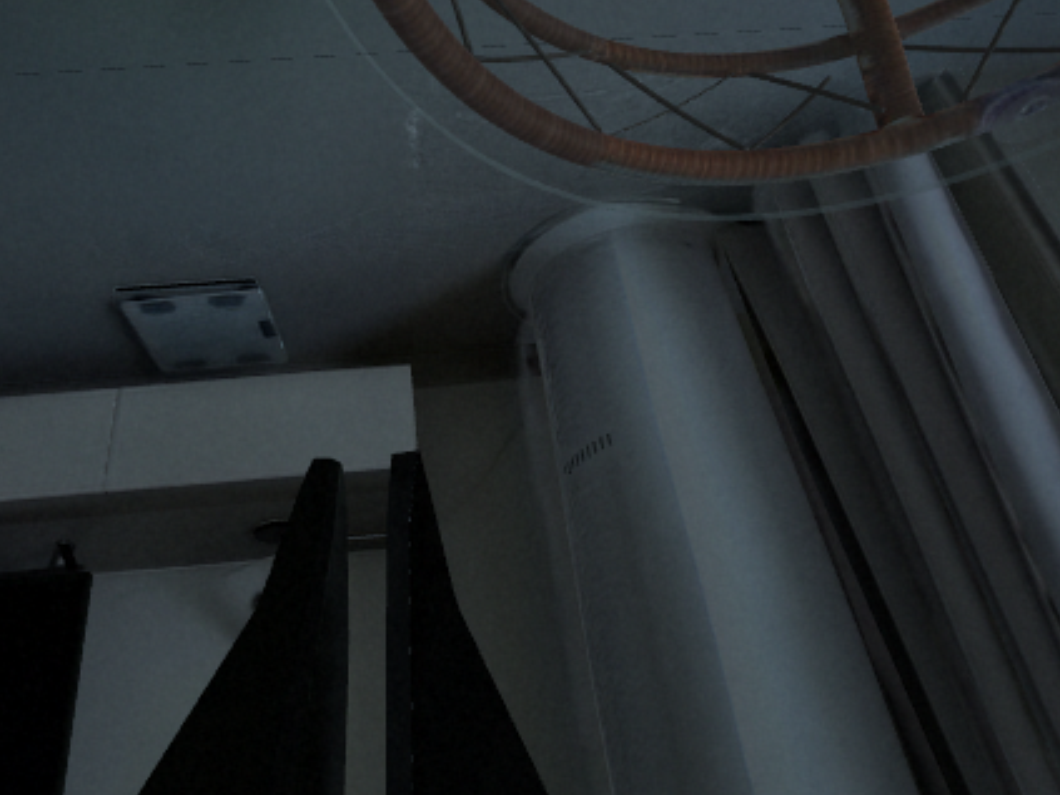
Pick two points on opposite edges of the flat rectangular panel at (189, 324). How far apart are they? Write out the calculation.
Actual size ≈ 25.3 cm
Edges: (133, 328), (273, 319)
Size in the image = √((273 − 133)² + (328 − 319)²) = 140 px
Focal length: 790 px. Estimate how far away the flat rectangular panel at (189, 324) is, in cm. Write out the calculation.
Depth = focal length × actual size / size in the image = 790 × 25.3 / 140 = 142.8 cm
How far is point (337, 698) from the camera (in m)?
0.12
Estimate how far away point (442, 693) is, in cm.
9.5
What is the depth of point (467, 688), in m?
0.10
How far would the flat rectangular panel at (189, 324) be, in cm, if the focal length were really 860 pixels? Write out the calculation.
Depth = focal length × actual size / size in the image = 860 × 25.3 / 140 = 155.4 cm
